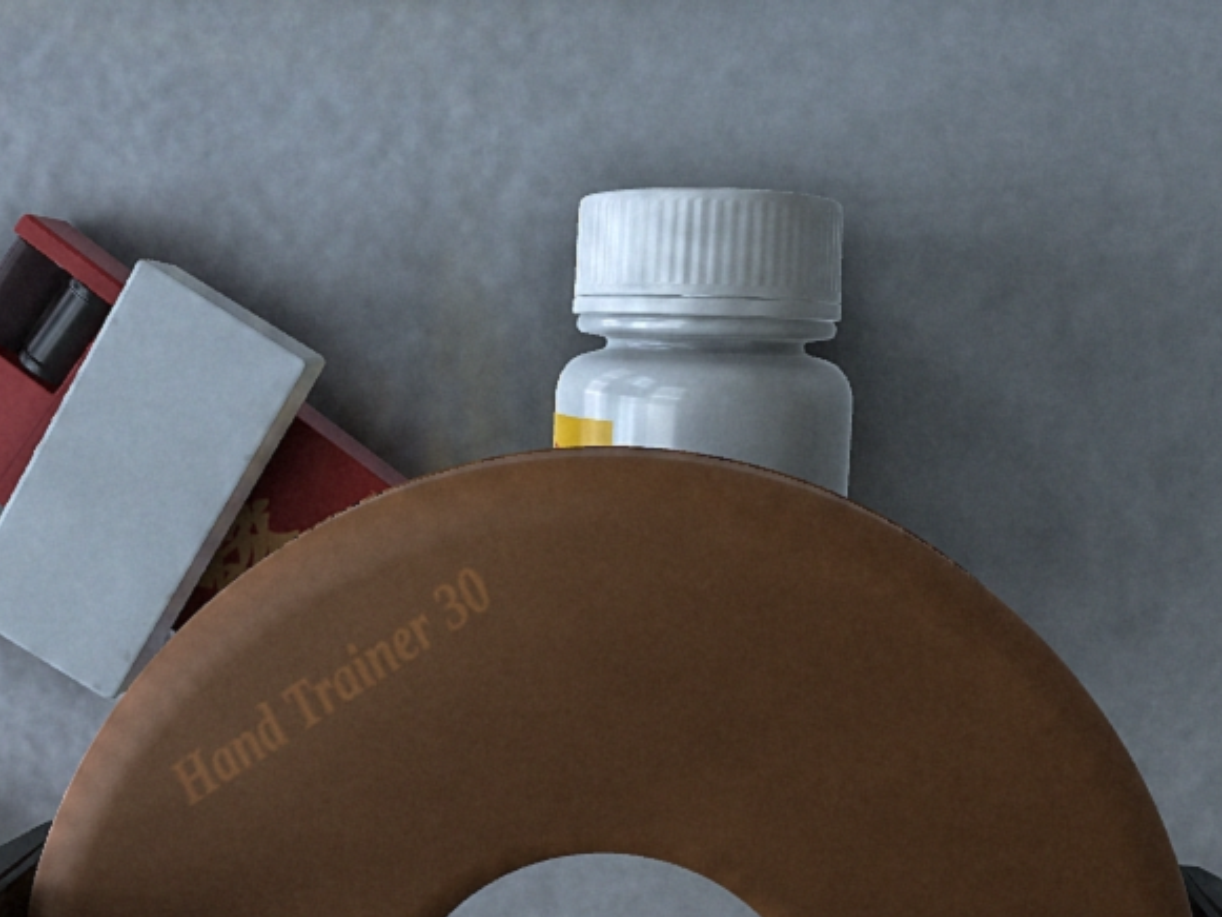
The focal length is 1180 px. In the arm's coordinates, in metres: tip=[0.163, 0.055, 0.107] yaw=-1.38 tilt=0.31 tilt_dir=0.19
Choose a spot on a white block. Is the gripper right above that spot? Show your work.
White block: at (76, 604)
Where the gripper would land: (618, 743)
Gap right in the picture ≈ -0.069 m
Gap up in the picture ≈ 0.011 m
Picture right, in the arm's axes = (cos(yaw), sin(yaw)) = (cos(-1.38), sin(-1.38)) = (0.190, -0.982)
Picture up, in the arm's axes = (-sin(yaw), cos(yaw)) = (0.982, 0.190)
Move = gap right × picture right + gap up × picture up = -0.069 × (0.190, -0.982) + 0.011 × (0.982, 0.190) = (-0.002, 0.070) m
Goal = tip + move = (0.163, 0.055) + (-0.002, 0.070) = (0.161, 0.125) m
Length of the move = √((-0.002)² + 0.070²) = 0.070 m
Lined up (within 0.02 m)? 0.070 ≥ 0.02, so no
